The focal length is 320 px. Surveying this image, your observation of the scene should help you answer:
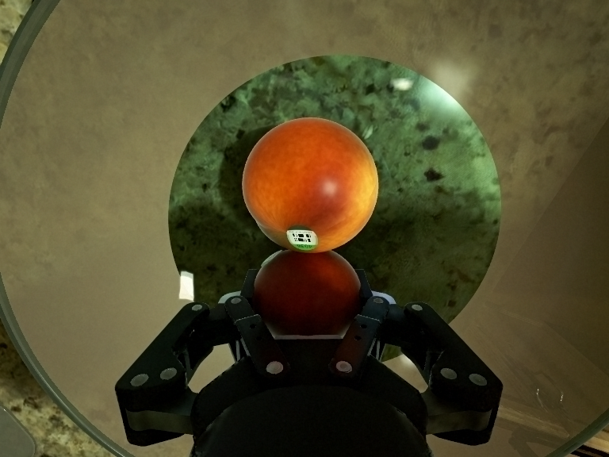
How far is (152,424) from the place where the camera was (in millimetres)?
116

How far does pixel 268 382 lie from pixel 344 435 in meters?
0.047

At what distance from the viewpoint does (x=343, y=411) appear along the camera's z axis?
7.7 cm

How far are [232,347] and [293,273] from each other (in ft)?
0.162

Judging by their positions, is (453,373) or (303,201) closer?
(453,373)

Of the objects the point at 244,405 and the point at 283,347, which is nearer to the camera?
the point at 244,405

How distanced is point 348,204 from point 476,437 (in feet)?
0.338

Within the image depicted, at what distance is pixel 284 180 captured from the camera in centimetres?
14.5

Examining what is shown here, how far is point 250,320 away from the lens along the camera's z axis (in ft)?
0.471

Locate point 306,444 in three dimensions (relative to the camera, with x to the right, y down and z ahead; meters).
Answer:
(0.000, 0.046, 0.068)

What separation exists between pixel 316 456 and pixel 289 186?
0.103 m

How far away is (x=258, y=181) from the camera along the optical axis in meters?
0.151

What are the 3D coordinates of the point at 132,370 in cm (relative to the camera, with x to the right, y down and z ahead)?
(-6.5, 5.3, 12.1)

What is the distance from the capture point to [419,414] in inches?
4.19

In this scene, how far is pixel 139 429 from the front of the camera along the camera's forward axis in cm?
11.6

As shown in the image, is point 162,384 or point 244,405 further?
point 162,384

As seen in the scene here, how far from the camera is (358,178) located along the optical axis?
14.9cm
